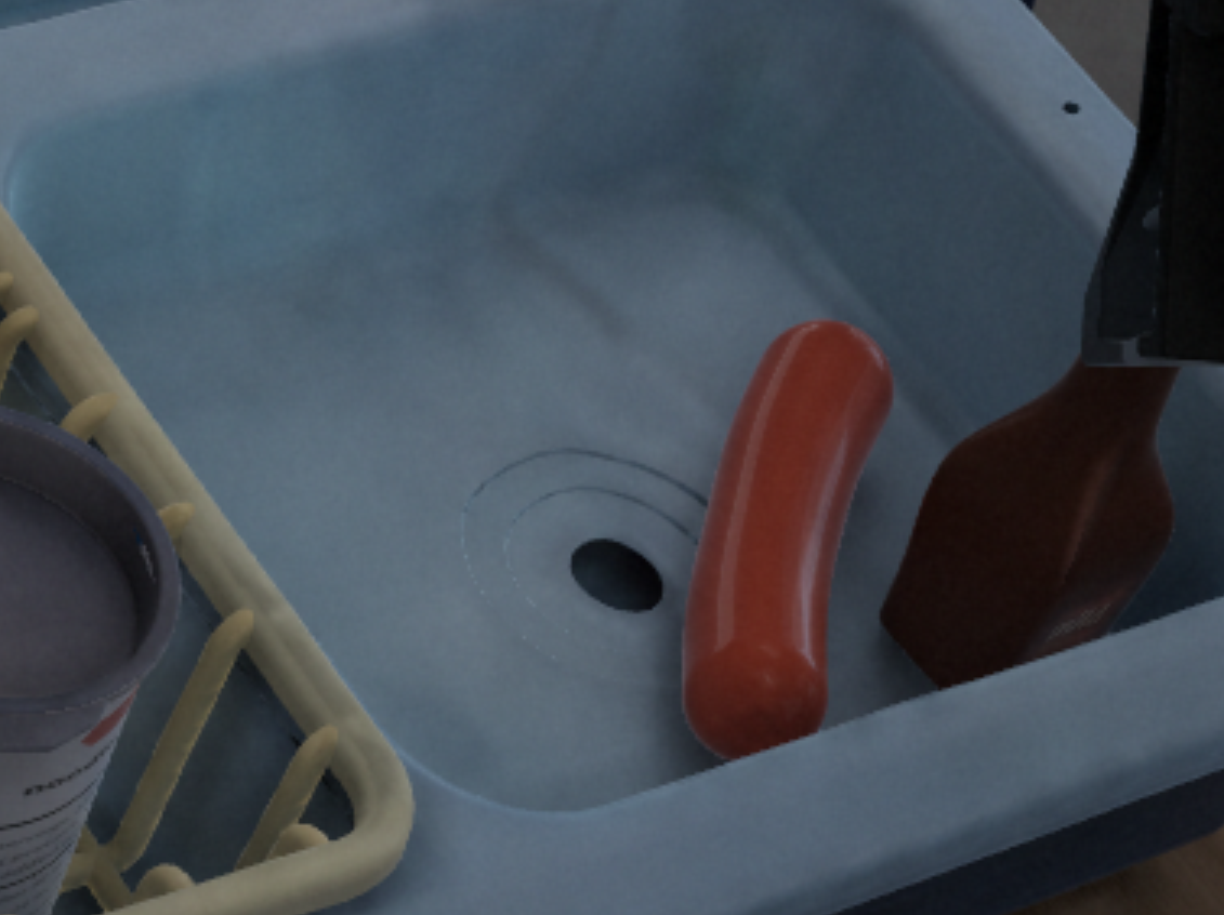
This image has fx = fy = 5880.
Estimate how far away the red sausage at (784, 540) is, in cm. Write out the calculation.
Actual size ~ 2.5 cm
Edges: (704, 523), (837, 552)
Size in the image = sqrt((837 - 704)**2 + (552 - 523)**2) = 136 px
Distance = focal length * actual size / size in the image = 5880 * 2.5 / 136 = 108.1 cm
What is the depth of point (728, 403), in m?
1.13
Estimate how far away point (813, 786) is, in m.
0.98
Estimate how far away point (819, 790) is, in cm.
98.0
